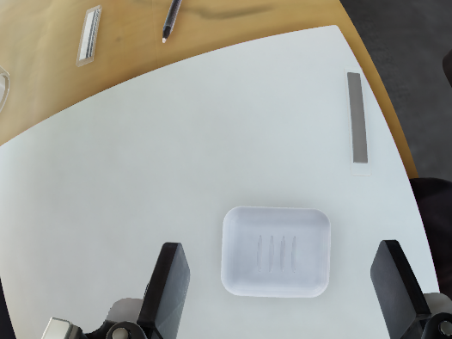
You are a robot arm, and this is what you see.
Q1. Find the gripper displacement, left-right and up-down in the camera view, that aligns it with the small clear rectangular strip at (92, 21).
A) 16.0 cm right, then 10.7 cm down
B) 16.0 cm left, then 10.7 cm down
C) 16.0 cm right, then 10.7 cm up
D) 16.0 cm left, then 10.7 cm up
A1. D) 16.0 cm left, then 10.7 cm up

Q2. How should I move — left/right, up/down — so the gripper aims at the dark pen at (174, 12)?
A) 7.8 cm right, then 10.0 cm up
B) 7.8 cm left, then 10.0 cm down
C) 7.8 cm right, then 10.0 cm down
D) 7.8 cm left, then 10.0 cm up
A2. D) 7.8 cm left, then 10.0 cm up

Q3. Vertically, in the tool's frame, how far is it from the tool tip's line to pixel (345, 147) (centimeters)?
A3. 2.0 cm up.

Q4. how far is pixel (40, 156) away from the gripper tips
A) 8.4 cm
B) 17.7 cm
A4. B) 17.7 cm

